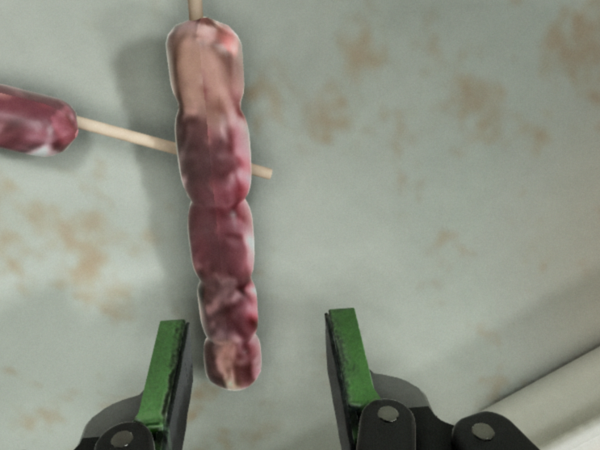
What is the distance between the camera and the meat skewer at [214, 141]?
I'd estimate 168 millimetres.
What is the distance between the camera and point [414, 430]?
I'd estimate 113 millimetres.
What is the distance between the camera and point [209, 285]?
I'd estimate 198 millimetres.
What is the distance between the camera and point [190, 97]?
I'd estimate 161 millimetres.
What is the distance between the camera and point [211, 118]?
I'd estimate 165 millimetres.
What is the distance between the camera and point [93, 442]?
I'd estimate 118 millimetres.
